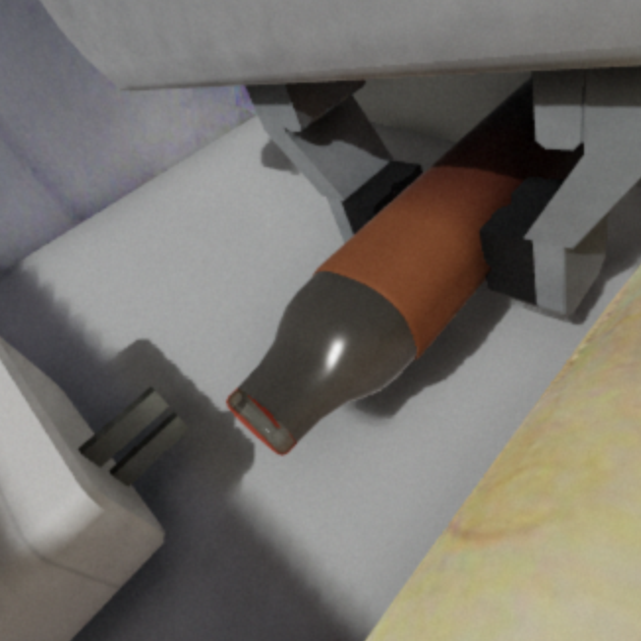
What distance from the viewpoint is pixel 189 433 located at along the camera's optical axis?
0.357 ft

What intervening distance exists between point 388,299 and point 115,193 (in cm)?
15.5

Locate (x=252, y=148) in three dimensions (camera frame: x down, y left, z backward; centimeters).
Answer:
(-7.8, 2.9, -19.0)

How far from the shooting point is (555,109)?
5.0 centimetres

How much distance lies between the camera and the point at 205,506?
0.10 metres

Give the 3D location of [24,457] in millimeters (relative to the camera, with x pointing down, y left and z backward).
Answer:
(20, 47, -76)

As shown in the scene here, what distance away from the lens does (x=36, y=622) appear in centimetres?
7.3

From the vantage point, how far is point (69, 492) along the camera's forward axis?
71mm

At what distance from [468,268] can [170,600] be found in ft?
0.26

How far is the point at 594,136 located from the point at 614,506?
0.04 meters

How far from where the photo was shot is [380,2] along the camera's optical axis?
0.154ft

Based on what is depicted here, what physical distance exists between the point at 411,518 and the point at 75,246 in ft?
0.49

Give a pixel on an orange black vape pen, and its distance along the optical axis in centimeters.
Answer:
(335, 347), 6.9 centimeters

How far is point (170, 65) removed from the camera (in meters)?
0.09

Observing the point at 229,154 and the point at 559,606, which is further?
the point at 229,154

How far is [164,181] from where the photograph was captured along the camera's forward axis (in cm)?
18.7

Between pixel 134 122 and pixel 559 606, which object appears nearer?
pixel 559 606

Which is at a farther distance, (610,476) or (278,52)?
(278,52)
